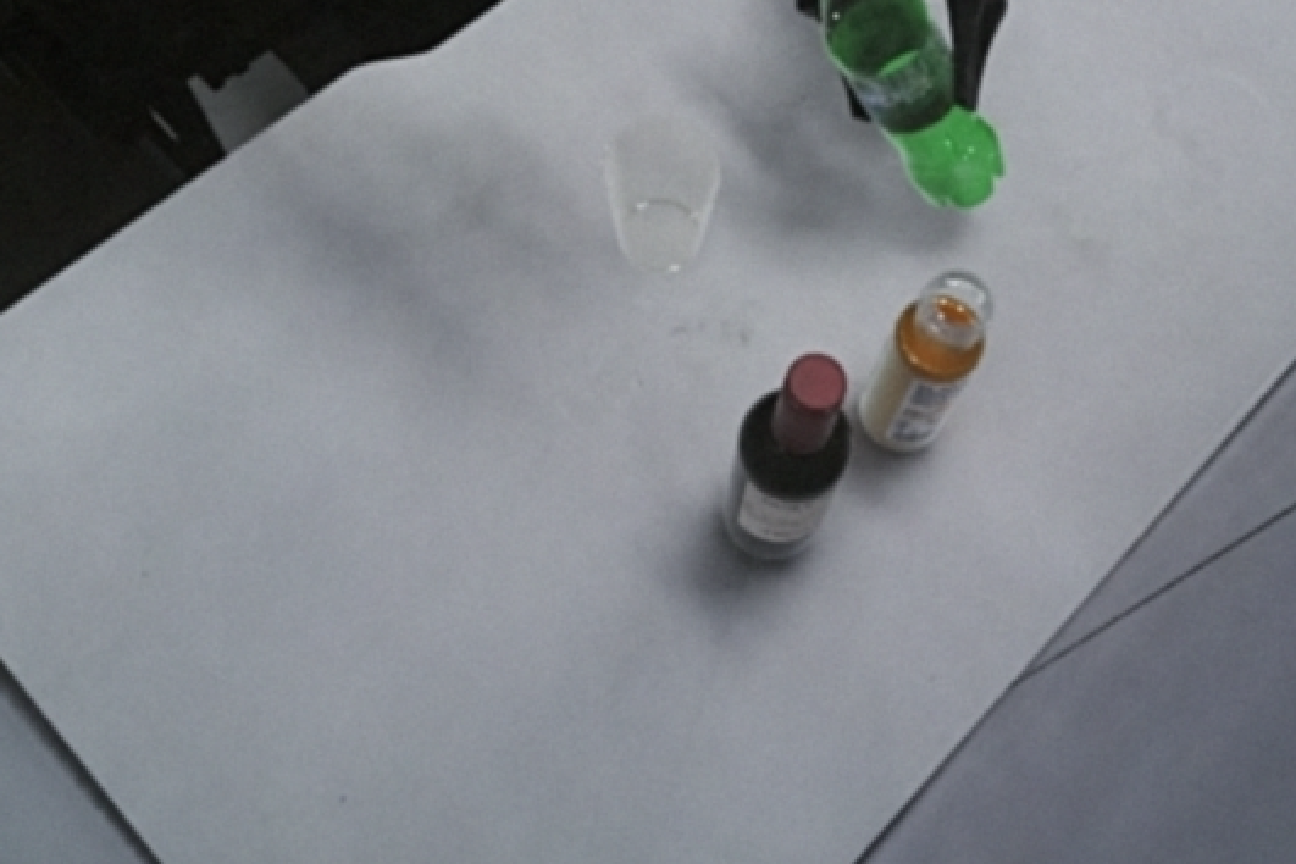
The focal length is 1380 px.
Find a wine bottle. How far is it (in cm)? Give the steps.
Position in the image: (806, 455)
Edges: (732, 457), (834, 495)
Apparent span = sqrt((834 - 732)**2 + (495 - 457)**2) = 109 px
Physical span ~ 5.7 cm
Distance from the camera = focal length * physical span / apparent span = 1380 * 5.7 / 109 = 72.2 cm
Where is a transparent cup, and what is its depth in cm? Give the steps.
Position in the image: (674, 203)
Edges: (611, 207), (724, 176)
Apparent span = sqrt((724 - 611)**2 + (207 - 176)**2) = 117 px
Physical span ~ 7.2 cm
Distance from the camera = focal length * physical span / apparent span = 1380 * 7.2 / 117 = 84.9 cm
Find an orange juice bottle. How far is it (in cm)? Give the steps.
Position in the image: (906, 403)
Edges: (888, 335), (966, 382)
Apparent span = sqrt((966 - 888)**2 + (382 - 335)**2) = 91 px
Physical span ~ 5.1 cm
Distance from the camera = focal length * physical span / apparent span = 1380 * 5.1 / 91 = 77.3 cm
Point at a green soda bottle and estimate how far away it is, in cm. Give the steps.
Position in the image: (928, 133)
Edges: (861, 104), (951, 49)
Apparent span = sqrt((951 - 861)**2 + (104 - 49)**2) = 105 px
Physical span ~ 6.1 cm
Distance from the camera = focal length * physical span / apparent span = 1380 * 6.1 / 105 = 80.2 cm
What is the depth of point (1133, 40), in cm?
103.7
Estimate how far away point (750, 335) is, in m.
0.906
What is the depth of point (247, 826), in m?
0.754
